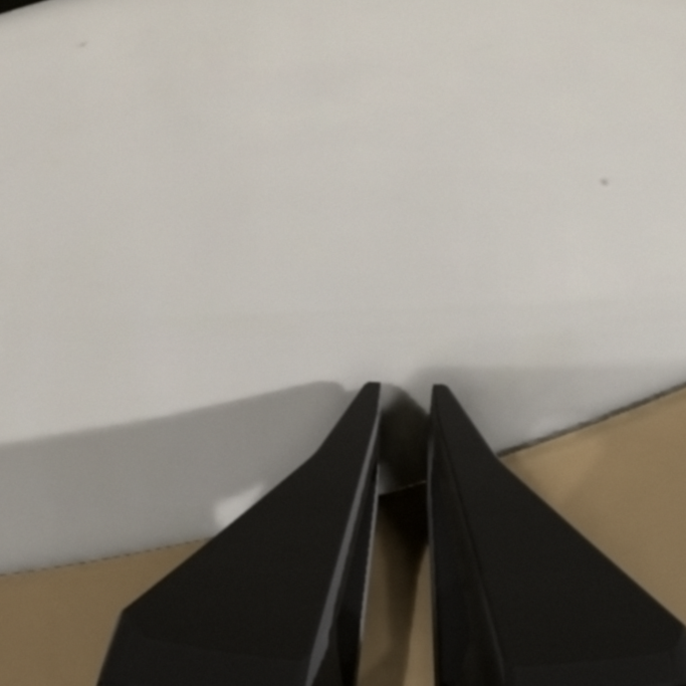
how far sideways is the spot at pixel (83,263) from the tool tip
3.2 in left
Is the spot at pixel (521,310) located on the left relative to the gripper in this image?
no
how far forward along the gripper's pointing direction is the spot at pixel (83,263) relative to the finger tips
1.0 in
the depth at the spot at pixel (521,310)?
5.0 in
